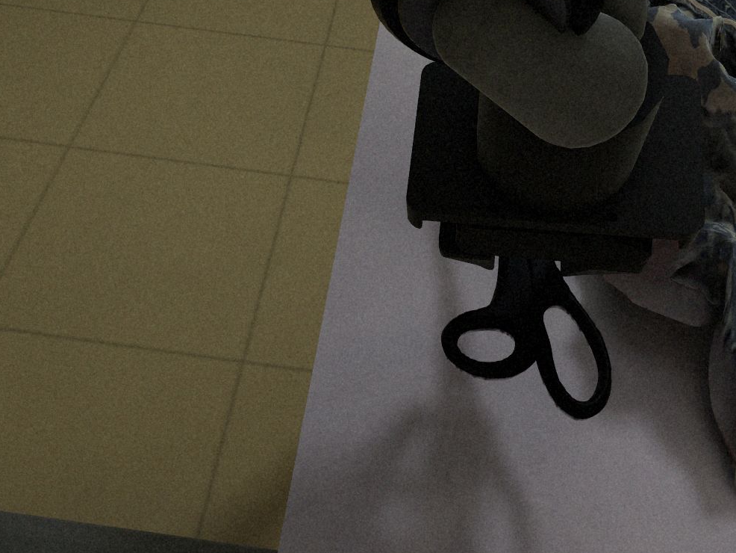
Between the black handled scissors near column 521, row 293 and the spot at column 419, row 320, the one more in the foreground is the black handled scissors near column 521, row 293.
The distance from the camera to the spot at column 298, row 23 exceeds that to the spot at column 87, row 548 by 1051 millimeters.
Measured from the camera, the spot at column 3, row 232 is 1513 millimeters away.
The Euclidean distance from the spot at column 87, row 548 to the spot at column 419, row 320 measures 679 millimeters.
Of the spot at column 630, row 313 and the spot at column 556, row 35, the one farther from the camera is the spot at column 630, row 313.
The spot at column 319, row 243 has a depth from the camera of 1547 millimeters.
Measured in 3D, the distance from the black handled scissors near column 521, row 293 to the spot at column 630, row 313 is 108 millimeters.
